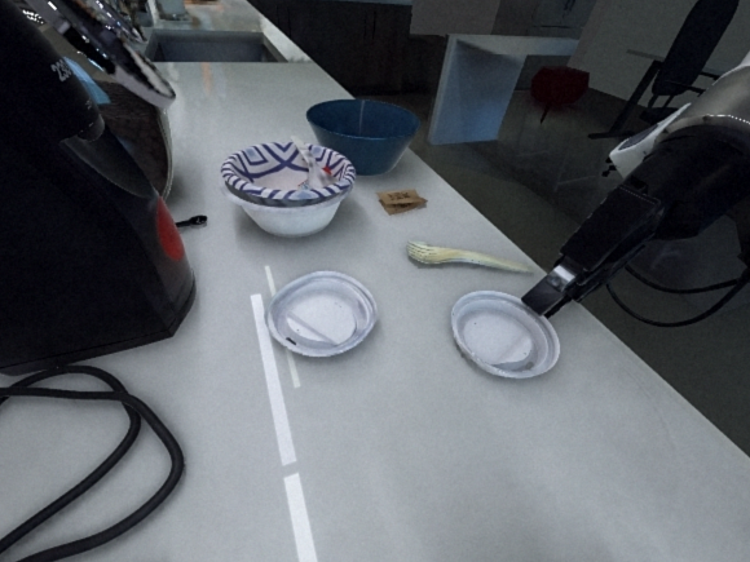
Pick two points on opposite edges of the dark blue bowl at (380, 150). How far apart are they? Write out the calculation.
Real size: about 14.3 cm
Edges: (315, 137), (413, 137)
Size in pixels = 413 - 315 = 98 px
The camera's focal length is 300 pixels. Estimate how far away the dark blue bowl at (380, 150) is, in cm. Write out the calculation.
Depth = focal length * real size / size in pixels = 300 * 14.3 / 98 = 43.8 cm
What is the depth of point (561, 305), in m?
0.28
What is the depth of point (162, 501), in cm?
17.7
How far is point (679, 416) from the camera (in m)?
0.24
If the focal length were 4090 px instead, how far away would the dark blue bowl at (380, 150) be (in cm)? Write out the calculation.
Depth = focal length * real size / size in pixels = 4090 * 14.3 / 98 = 596.8 cm
